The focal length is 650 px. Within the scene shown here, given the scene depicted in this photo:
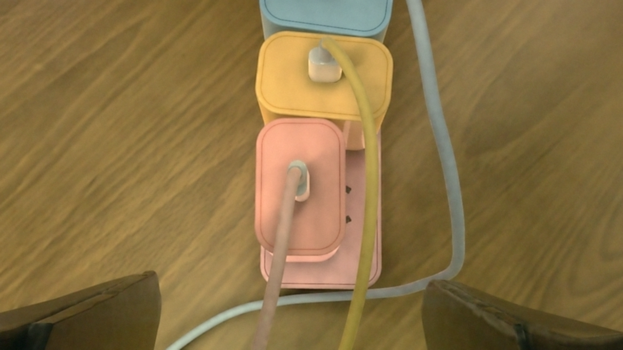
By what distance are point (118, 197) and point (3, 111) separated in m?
0.063

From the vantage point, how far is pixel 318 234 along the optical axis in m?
0.198

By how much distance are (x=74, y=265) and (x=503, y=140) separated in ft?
0.608

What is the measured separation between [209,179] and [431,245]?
96mm

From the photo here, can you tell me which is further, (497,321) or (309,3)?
(309,3)

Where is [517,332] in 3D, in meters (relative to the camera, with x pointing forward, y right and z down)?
(0.091, 0.029, 0.022)

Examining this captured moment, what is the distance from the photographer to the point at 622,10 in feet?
0.941

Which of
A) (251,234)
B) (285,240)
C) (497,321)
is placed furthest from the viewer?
(251,234)

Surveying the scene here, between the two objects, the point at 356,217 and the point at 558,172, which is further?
the point at 558,172

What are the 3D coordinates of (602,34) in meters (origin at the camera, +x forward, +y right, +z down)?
(0.285, 0.127, -0.061)

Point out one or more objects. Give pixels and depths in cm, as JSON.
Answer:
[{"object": "pink usb cable", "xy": [288, 210], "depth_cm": 15.8}, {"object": "yellow usb cable", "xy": [371, 197], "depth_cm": 15.1}, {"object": "blue usb cable", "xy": [429, 73], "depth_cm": 14.9}]

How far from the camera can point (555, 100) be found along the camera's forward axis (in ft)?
0.916

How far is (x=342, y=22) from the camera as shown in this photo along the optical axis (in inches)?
8.26

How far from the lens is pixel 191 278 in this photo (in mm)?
266

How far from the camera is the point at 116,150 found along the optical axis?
27.5 cm

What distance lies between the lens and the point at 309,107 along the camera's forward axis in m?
0.205

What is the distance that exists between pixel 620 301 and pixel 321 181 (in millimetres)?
145

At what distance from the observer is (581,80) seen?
0.922ft
